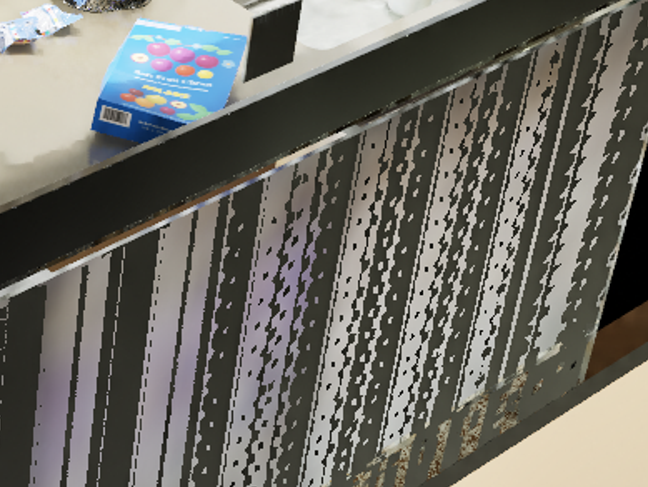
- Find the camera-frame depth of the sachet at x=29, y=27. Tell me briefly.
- The sachet at x=29, y=27 sits 335 centimetres from the camera.
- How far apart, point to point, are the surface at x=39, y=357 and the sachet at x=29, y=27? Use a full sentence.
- The Euclidean distance from the surface at x=39, y=357 to the sachet at x=29, y=27 measures 56 centimetres.
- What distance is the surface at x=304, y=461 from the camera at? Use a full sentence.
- The surface at x=304, y=461 lies at roughly 377 centimetres from the camera.
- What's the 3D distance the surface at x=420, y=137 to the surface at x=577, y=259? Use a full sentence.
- The distance separating the surface at x=420, y=137 and the surface at x=577, y=259 is roughly 73 centimetres.
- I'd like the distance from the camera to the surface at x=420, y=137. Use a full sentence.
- The z-distance from the camera to the surface at x=420, y=137 is 351 centimetres.
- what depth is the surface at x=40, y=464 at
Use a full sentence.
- The camera's distance to the surface at x=40, y=464 comes out to 319 centimetres.
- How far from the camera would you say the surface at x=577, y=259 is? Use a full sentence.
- The surface at x=577, y=259 lies at roughly 414 centimetres from the camera.
